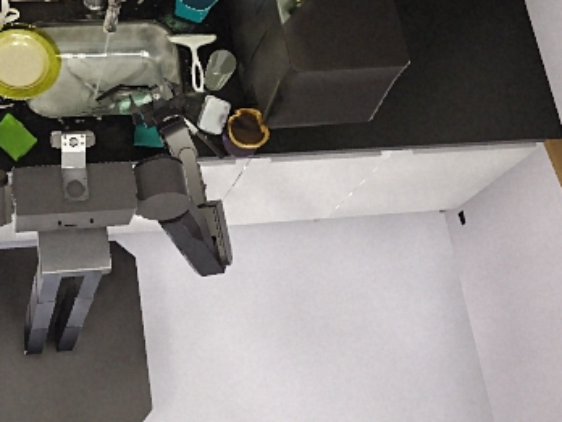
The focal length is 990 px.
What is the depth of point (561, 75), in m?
3.002
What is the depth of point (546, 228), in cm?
311.6
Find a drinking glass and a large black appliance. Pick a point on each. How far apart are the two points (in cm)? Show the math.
Drinking glass: at (218, 67), depth ≈ 280.8 cm
Large black appliance: at (351, 39), depth ≈ 247.5 cm
Offset in the image plane ≈ 32.7 cm
Depth offset = 280.8 − 247.5 = 33.3 cm
Distance = √(offset in the image plane² + depth offset²) = √(32.7² + 33.3²) = 46.7 cm
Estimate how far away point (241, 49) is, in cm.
280.0
